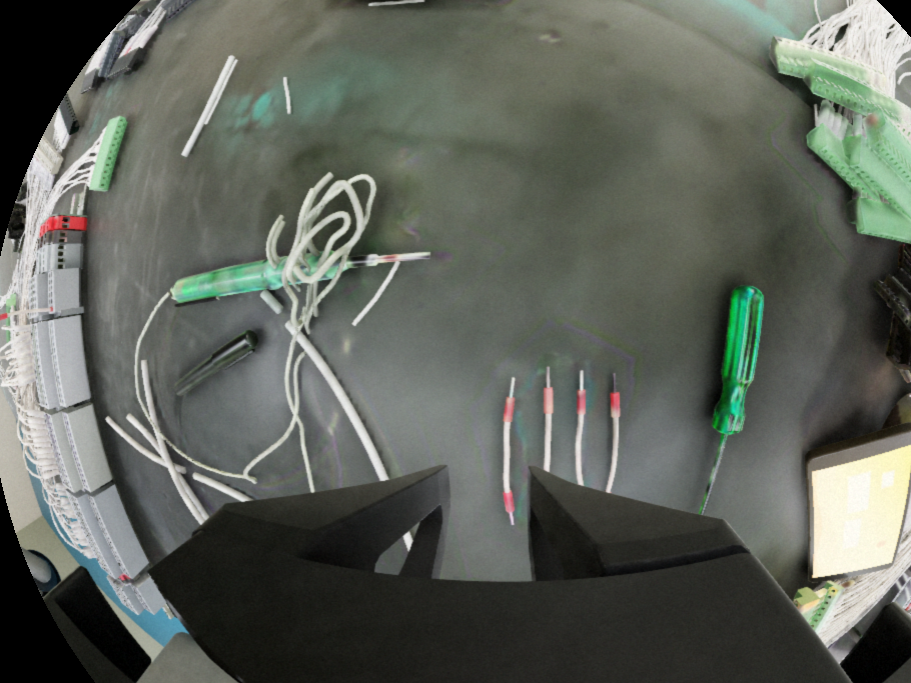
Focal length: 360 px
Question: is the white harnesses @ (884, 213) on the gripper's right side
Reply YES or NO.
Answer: YES

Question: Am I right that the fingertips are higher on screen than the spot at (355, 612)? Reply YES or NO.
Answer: YES

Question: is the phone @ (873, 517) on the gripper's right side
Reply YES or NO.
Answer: YES

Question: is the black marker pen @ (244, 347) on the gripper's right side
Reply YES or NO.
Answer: NO

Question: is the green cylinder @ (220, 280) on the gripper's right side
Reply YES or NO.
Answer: NO

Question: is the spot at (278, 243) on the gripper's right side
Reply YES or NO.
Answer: NO

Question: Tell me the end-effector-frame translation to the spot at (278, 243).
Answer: 3.9 inches left, 3.4 inches up, 1.8 inches forward

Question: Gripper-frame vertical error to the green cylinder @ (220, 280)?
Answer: 2.8 inches up

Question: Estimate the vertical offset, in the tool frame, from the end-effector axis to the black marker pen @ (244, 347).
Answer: 1.5 inches up

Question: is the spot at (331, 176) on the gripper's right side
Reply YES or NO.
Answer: NO

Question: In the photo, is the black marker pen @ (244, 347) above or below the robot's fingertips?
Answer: above

